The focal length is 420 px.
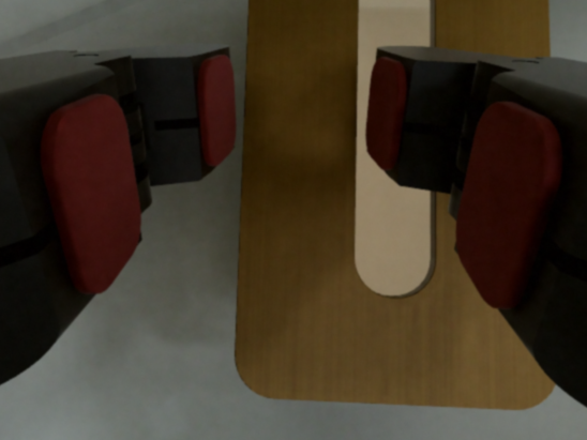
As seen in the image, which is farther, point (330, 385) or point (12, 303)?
point (330, 385)

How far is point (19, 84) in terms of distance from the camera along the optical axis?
0.211 feet

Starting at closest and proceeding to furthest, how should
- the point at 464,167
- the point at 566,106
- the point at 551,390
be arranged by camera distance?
the point at 566,106 < the point at 464,167 < the point at 551,390

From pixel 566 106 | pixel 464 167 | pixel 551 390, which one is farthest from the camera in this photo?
pixel 551 390

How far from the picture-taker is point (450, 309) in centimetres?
16.3

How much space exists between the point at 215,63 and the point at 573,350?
0.377 feet

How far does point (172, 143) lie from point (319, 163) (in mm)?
64

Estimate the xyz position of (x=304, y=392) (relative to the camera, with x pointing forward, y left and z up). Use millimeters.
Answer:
(162, -4, -67)

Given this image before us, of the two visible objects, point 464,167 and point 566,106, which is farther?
point 464,167

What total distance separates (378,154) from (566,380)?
0.298ft

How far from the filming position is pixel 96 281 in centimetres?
7.4

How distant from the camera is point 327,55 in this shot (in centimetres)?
17.1

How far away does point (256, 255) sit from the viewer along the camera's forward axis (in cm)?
16.6

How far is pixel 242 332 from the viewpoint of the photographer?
0.164m

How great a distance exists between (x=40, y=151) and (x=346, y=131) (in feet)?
0.412

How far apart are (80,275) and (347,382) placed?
4.76 inches

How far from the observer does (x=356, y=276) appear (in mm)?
165

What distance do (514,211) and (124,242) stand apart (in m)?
0.073

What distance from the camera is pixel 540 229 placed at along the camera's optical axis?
6.3 cm

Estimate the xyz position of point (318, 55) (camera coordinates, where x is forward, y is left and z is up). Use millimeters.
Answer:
(171, -10, 68)

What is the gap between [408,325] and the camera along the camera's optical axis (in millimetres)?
163

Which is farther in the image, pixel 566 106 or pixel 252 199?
pixel 252 199

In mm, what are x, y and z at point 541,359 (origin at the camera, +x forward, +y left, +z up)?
(66, -39, -22)
